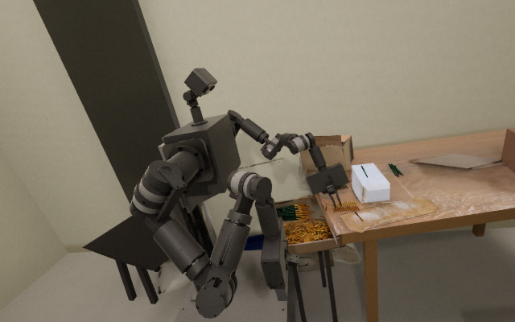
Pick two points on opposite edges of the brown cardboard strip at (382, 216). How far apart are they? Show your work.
Physical size ≈ 36.1 cm
Edge pixels: (346, 225), (434, 204)
Size in the image = √((434 − 346)² + (225 − 204)²) = 90 px
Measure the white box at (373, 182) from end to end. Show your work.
Physical size ≈ 17.6 cm
Edge pixels: (351, 184), (388, 181)
Size in the image = √((388 − 351)² + (184 − 181)²) = 37 px
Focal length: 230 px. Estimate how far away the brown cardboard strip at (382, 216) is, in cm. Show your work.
Depth = focal length × physical size / size in the image = 230 × 36.1 / 90 = 92.3 cm
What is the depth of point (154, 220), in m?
0.592
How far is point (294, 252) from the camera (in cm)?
105.4
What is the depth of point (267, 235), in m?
0.547
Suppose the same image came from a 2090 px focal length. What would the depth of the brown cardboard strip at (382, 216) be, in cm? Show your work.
Depth = focal length × physical size / size in the image = 2090 × 36.1 / 90 = 838.3 cm
